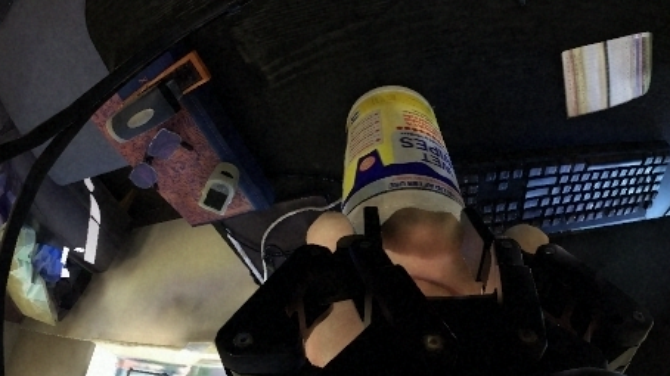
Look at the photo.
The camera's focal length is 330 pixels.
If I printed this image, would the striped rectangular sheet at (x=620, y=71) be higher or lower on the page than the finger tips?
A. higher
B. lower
A
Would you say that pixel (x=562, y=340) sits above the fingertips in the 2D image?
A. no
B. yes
A
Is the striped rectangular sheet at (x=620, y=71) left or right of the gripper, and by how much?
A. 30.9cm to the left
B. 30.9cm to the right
B
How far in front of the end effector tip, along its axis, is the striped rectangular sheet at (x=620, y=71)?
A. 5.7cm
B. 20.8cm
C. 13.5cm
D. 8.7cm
B
